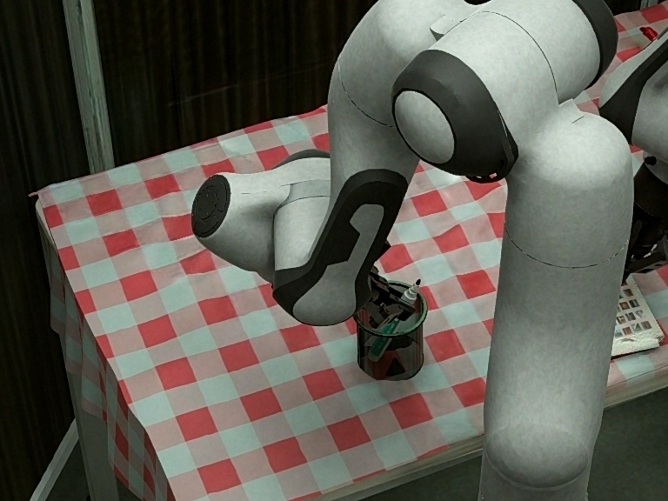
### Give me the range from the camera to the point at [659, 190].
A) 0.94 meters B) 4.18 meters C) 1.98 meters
C

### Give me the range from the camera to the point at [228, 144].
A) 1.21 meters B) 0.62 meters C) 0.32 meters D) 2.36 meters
D

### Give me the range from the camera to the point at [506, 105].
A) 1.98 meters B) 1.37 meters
B

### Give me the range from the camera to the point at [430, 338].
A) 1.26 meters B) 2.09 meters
B

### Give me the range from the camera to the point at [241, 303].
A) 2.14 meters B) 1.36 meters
A

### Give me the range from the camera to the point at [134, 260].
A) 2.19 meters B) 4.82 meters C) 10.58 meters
A

